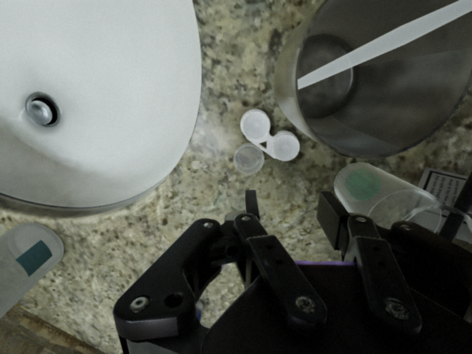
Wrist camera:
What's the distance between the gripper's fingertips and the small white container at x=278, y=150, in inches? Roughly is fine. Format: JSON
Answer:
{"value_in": 3}
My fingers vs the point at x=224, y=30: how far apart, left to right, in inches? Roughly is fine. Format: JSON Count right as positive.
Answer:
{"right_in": -2}
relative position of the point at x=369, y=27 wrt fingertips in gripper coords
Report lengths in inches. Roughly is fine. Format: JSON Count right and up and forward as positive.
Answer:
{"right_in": 2, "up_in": 4, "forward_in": 1}
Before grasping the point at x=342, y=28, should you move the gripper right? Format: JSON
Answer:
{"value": true}
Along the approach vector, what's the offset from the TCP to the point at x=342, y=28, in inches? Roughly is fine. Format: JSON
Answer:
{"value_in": 2}
